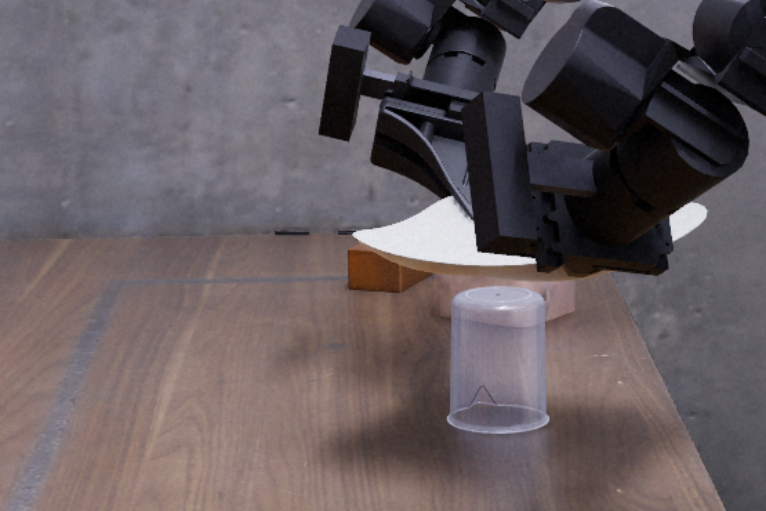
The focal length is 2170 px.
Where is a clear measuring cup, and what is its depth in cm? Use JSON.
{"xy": [497, 377], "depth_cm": 158.3}
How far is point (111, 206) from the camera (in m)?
2.347
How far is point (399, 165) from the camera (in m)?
1.652
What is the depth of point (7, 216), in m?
2.359
